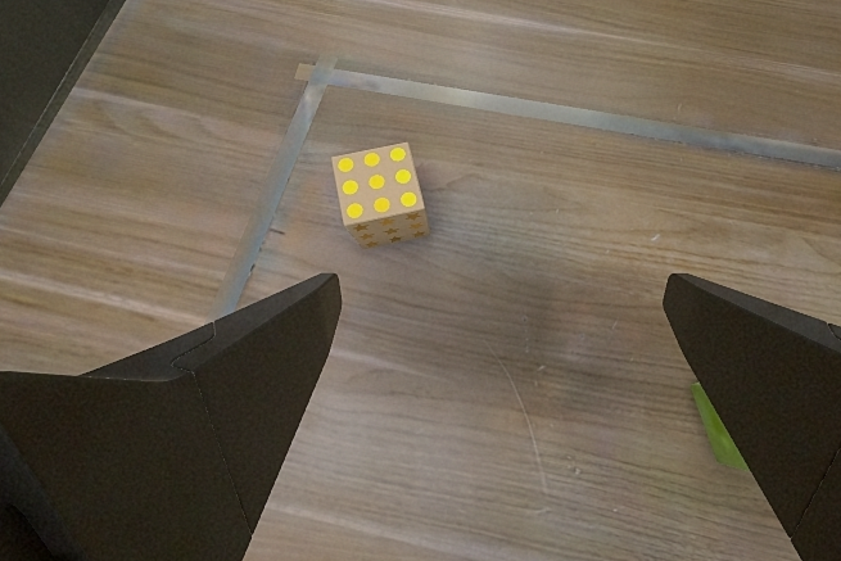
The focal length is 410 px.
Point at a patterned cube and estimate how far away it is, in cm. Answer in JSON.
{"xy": [370, 213], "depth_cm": 28.2}
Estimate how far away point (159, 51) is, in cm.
39.1
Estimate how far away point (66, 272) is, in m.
0.327
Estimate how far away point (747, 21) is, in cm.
40.6
